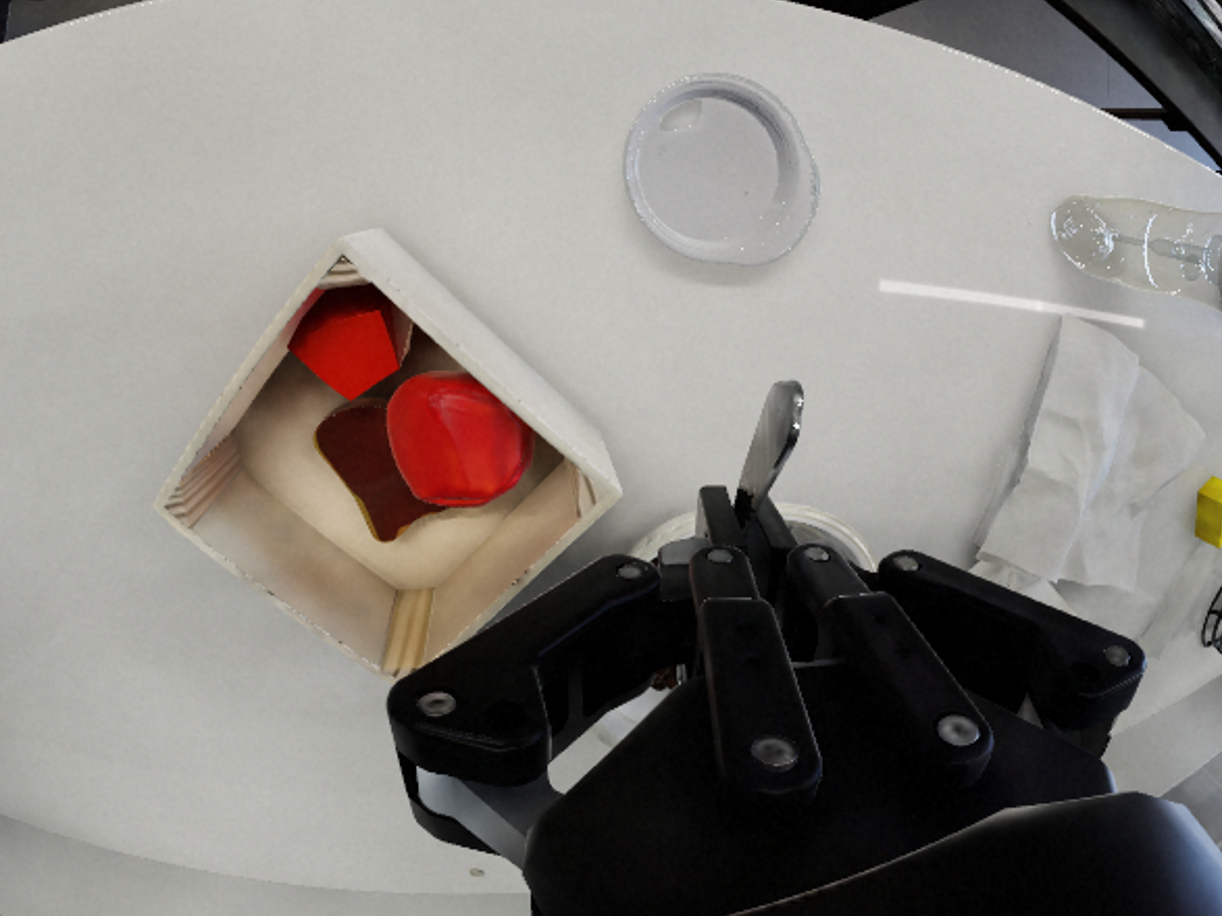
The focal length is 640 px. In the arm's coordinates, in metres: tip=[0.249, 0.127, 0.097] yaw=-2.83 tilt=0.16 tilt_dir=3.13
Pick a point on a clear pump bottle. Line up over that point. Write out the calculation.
Clear pump bottle: pixel (1160, 244)
Spot straight below the gripper: (639, 385)
Gap right in the picture ≈ 0.241 m
Gap up in the picture ≈ 0.094 m
Picture right, in the arm's axes = (cos(yaw), sin(yaw)) = (cos(-2.83), sin(-2.83)) = (-0.952, -0.307)
Picture up, in the arm's axes = (-sin(yaw), cos(yaw)) = (0.307, -0.952)
Move = gap right × picture right + gap up × picture up = 0.241 × (-0.952, -0.307) + 0.094 × (0.307, -0.952) = (-0.201, -0.163) m
Goal = tip + move = (0.249, 0.127) + (-0.201, -0.163) = (0.048, -0.036) m
Distance to move = √((-0.201)² + (-0.163)²) = 0.259 m
Lined up already (within 0.02 m)? 0.259 ≥ 0.02, so no
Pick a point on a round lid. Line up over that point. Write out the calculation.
Round lid: pixel (700, 217)
Spot straight below the gripper: (639, 385)
Gap right in the picture ≈ 0.023 m
Gap up in the picture ≈ 0.075 m
Picture right, in the arm's axes = (cos(yaw), sin(yaw)) = (cos(-2.83), sin(-2.83)) = (-0.952, -0.307)
Picture up, in the arm's axes = (-sin(yaw), cos(yaw)) = (0.307, -0.952)
Move = gap right × picture right + gap up × picture up = 0.023 × (-0.952, -0.307) + 0.075 × (0.307, -0.952) = (0.001, -0.078) m
Goal = tip + move = (0.249, 0.127) + (0.001, -0.078) = (0.250, 0.049) m
Distance to move = √(0.001² + (-0.078)²) = 0.078 m
Lined up already (within 0.02 m)? 0.078 ≥ 0.02, so no
